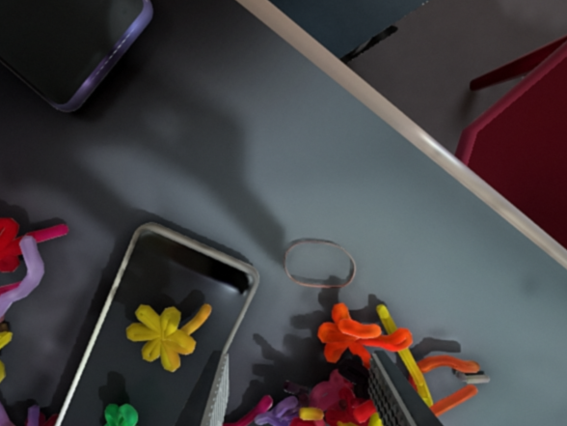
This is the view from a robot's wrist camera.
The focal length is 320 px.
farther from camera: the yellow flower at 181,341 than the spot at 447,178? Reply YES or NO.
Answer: NO
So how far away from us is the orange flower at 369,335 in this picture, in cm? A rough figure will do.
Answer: Approximately 19cm
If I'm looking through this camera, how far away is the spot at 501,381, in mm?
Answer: Approximately 231mm
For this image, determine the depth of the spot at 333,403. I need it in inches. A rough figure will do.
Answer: Approximately 8in
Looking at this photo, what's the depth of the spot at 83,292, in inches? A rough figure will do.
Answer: Approximately 8in
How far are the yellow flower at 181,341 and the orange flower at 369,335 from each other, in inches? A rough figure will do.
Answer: Approximately 4in
